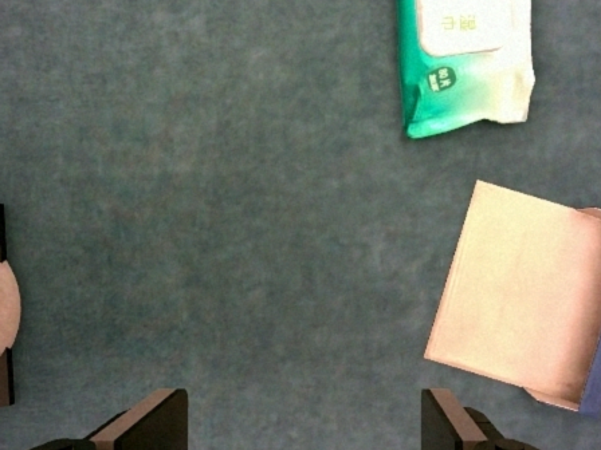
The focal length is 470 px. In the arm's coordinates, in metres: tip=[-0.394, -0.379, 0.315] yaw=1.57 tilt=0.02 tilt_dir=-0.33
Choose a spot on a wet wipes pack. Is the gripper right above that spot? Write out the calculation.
Wet wipes pack: pixel (478, 68)
Spot straight below the gripper: (332, 298)
Gap right in the image ≈ 0.116 m
Gap up in the image ≈ 0.185 m
Image right, in the arm's axes = (cos(yaw), sin(yaw)) = (cos(1.57), sin(1.57)) = (0.001, 1.000)
Image up, in the arm's axes = (-sin(yaw), cos(yaw)) = (-1.000, 0.001)
Move = gap right × image right + gap up × image up = 0.116 × (0.001, 1.000) + 0.185 × (-1.000, 0.001) = (-0.185, 0.116) m
New position = tip + move = (-0.394, -0.379) + (-0.185, 0.116) = (-0.579, -0.263) m
Distance to move = √((-0.185)² + 0.116²) = 0.218 m
Lined up (within 0.02 m)? 0.218 ≥ 0.02, so no
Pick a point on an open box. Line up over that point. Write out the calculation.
Open box: pixel (503, 318)
Spot straight below the gripper: (332, 298)
Gap right in the image ≈ 0.144 m
Gap up in the image ≈ -0.016 m
Image right, in the arm's axes = (cos(yaw), sin(yaw)) = (cos(1.57), sin(1.57)) = (0.001, 1.000)
Image up, in the arm's axes = (-sin(yaw), cos(yaw)) = (-1.000, 0.001)
Move = gap right × image right + gap up × image up = 0.144 × (0.001, 1.000) + (-0.016) × (-1.000, 0.001) = (0.016, 0.144) m
New position = tip + move = (-0.394, -0.379) + (0.016, 0.144) = (-0.378, -0.235) m
Distance to move = √(0.016² + 0.144²) = 0.145 m
Lined up before the move (within 0.02 m)? 0.145 ≥ 0.02, so no
